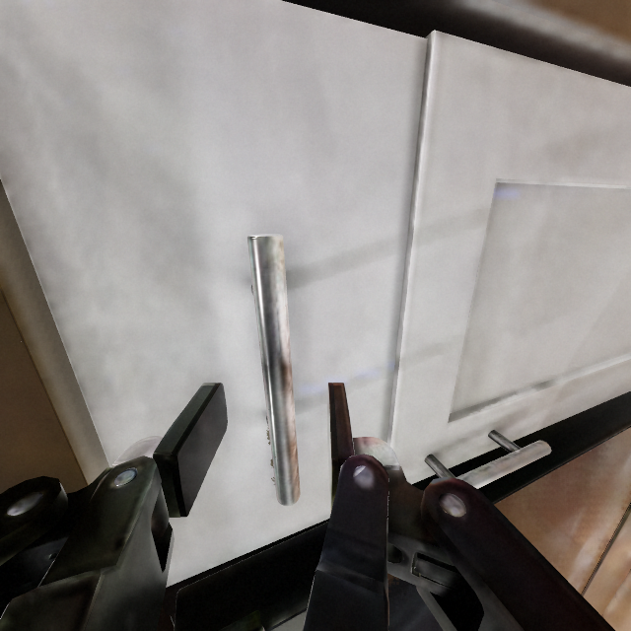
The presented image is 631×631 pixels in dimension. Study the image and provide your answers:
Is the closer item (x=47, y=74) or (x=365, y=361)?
(x=47, y=74)

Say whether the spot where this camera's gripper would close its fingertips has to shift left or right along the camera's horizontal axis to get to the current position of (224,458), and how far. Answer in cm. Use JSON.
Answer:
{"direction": "left", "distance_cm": 3.5}

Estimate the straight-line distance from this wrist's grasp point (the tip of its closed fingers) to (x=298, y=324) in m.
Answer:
0.04

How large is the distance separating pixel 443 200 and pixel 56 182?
0.17 metres

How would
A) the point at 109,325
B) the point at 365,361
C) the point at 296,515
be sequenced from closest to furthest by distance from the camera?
the point at 109,325, the point at 365,361, the point at 296,515

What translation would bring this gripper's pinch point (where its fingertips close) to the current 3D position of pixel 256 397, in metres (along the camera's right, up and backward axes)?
(-0.016, -0.010, -0.033)

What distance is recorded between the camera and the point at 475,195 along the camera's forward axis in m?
0.15

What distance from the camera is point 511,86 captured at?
0.449ft

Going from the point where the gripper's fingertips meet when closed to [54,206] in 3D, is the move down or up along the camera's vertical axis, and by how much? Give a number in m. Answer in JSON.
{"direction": "up", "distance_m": 0.073}

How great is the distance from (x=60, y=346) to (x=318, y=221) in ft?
0.41

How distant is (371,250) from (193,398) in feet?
0.35

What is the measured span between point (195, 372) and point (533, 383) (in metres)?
0.31

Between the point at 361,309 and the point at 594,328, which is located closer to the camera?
the point at 361,309

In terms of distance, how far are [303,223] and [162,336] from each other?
82 millimetres

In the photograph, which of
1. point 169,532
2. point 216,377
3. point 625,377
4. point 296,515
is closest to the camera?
point 169,532

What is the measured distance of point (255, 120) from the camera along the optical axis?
103 mm

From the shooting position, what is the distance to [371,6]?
4.71 inches

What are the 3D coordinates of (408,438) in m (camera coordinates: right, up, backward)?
(0.072, -0.095, -0.202)

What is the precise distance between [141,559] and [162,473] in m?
0.02

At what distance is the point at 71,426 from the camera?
10.9 cm

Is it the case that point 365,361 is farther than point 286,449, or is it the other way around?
point 365,361

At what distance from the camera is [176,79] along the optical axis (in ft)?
0.30

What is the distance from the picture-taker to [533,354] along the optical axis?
0.24 metres

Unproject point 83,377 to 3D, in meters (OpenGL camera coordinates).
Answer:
(-0.098, -0.026, -0.110)

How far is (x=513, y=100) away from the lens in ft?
0.46

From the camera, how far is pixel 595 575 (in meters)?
0.50

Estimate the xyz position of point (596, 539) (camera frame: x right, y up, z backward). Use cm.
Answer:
(45.8, -36.5, -42.3)
